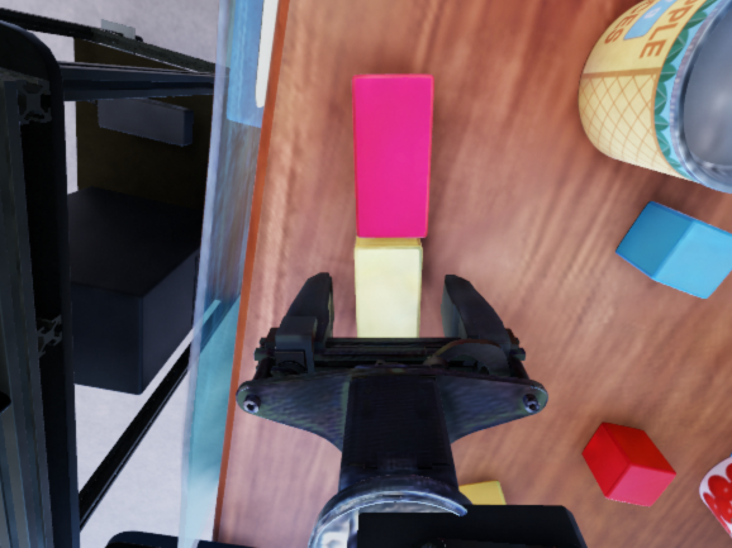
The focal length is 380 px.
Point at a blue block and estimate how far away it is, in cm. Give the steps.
Pixel: (661, 249)
Opposite edges: (667, 284), (695, 218)
Apparent size = √((695 - 667)² + (284 - 218)²) = 72 px
True size ≈ 2.9 cm
Distance from the camera = focal length × true size / apparent size = 380 × 2.9 / 72 = 15.3 cm
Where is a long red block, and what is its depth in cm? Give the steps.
Pixel: (383, 211)
Opposite edges: (393, 73), (393, 237)
Apparent size = 237 - 73 = 164 px
True size ≈ 6.1 cm
Distance from the camera = focal length × true size / apparent size = 380 × 6.1 / 164 = 14.1 cm
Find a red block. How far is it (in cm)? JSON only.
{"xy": [624, 466], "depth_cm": 20.8}
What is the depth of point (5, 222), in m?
0.186
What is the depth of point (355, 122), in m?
0.137
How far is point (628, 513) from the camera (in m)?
0.265
